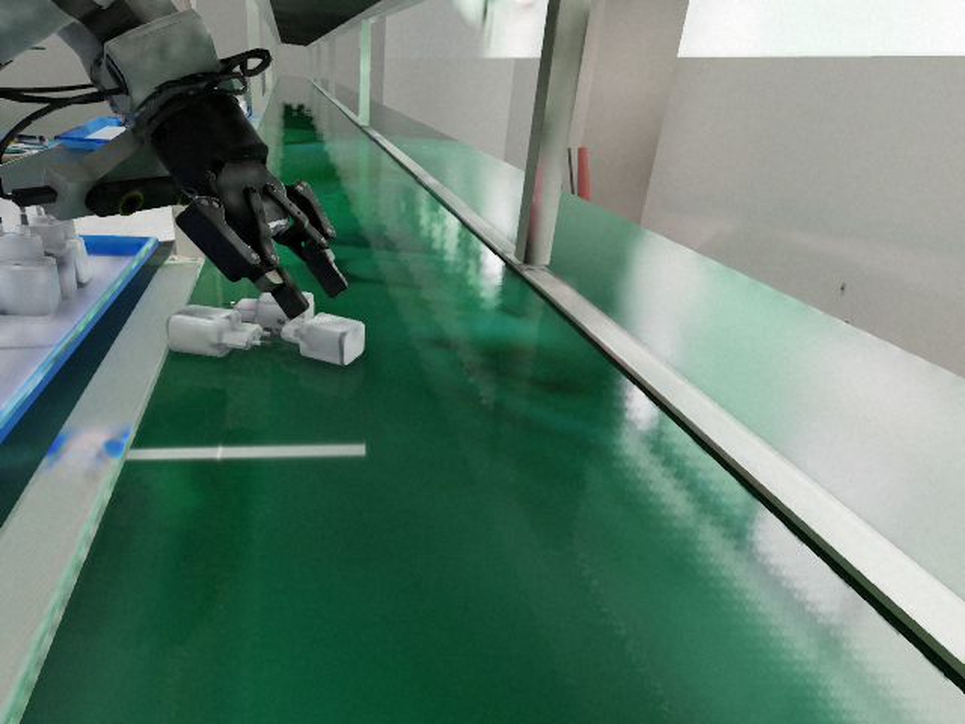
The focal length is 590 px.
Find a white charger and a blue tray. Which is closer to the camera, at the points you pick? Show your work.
White charger: pixel (318, 334), depth ≈ 48.5 cm
Blue tray: pixel (8, 417), depth ≈ 32.6 cm
Depths: 32.6 < 48.5
Closer: blue tray
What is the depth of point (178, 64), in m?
0.403
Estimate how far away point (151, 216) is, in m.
0.822
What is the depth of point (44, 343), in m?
0.448
